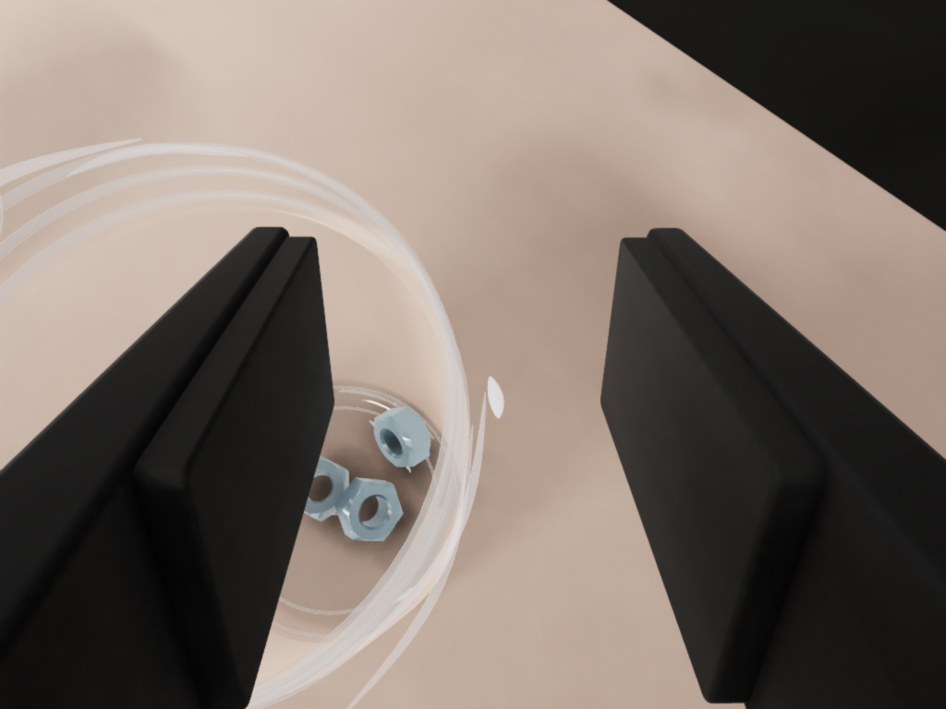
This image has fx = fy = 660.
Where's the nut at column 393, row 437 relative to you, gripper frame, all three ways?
left 23 mm, down 94 mm, forward 106 mm
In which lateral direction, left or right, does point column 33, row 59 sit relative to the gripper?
left
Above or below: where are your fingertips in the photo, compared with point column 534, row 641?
above
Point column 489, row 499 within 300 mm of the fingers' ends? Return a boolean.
true
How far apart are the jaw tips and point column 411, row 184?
192 mm
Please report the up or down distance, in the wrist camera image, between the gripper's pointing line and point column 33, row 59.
up 9 mm
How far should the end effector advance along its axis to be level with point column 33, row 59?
232 mm
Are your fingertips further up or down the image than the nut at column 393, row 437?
up
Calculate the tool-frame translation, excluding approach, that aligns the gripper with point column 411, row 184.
left 19 mm, down 33 mm
